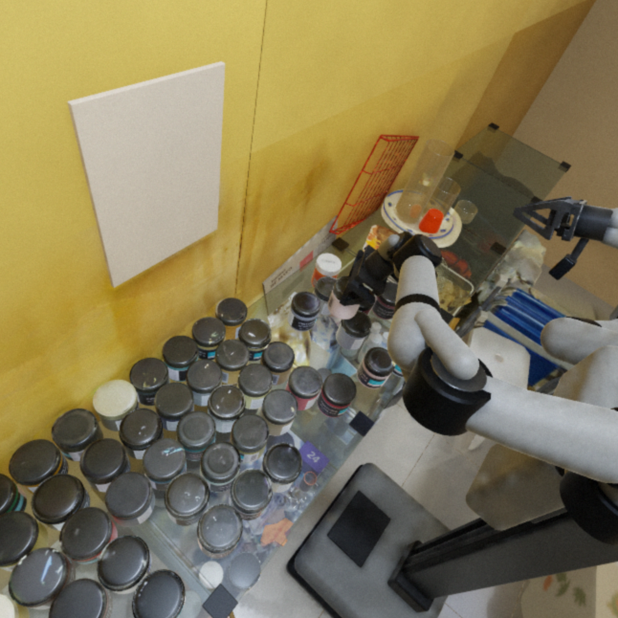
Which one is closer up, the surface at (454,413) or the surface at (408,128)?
The surface at (454,413).

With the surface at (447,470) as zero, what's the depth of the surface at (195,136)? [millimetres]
-1356 mm.

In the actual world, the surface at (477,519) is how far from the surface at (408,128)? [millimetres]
1068 mm.

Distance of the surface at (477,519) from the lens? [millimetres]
1086 mm.

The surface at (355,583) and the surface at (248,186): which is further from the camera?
The surface at (355,583).

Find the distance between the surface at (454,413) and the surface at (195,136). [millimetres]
474 mm.

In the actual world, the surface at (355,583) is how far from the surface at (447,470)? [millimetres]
718 mm.

